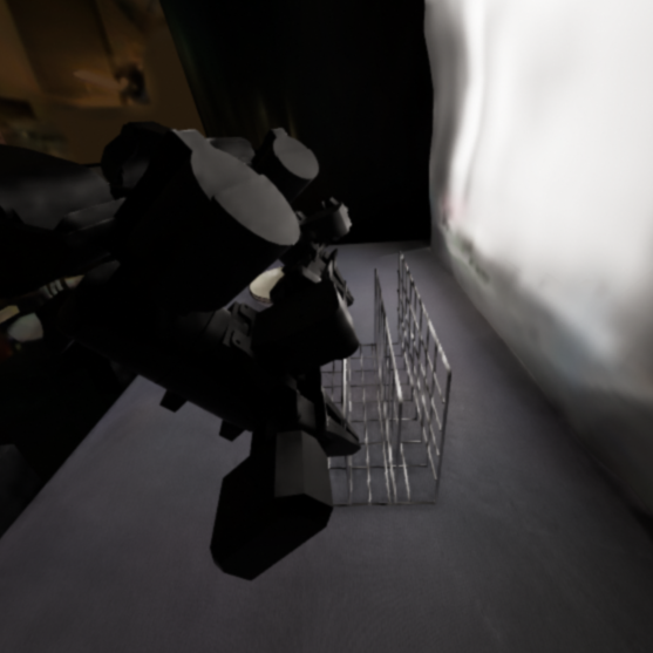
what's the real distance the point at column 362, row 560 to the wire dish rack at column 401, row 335 25.2 cm.
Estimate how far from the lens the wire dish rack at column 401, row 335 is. 45.9 cm.
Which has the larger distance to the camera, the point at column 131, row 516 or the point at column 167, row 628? The point at column 131, row 516.
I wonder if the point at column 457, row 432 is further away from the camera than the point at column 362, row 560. Yes.
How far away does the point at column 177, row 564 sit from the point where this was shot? 32.5 cm.
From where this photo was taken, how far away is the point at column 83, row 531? 35.8 cm.
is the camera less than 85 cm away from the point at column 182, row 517 Yes.
